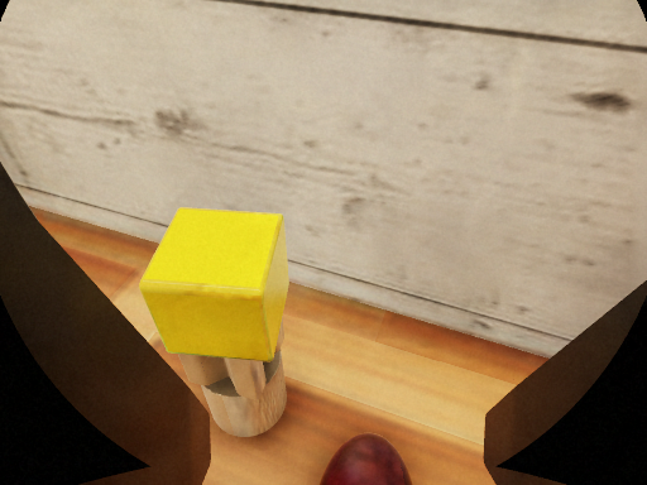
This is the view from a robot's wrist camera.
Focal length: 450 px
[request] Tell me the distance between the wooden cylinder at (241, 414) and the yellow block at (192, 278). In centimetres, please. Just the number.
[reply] 6.6
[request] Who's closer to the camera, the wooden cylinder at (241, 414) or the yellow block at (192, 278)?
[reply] yellow block
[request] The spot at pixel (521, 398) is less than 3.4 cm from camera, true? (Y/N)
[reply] N
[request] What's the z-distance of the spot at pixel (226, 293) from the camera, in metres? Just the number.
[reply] 0.101
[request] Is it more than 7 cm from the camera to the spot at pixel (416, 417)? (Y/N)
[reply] Y
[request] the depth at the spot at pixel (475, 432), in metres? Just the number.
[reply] 0.162
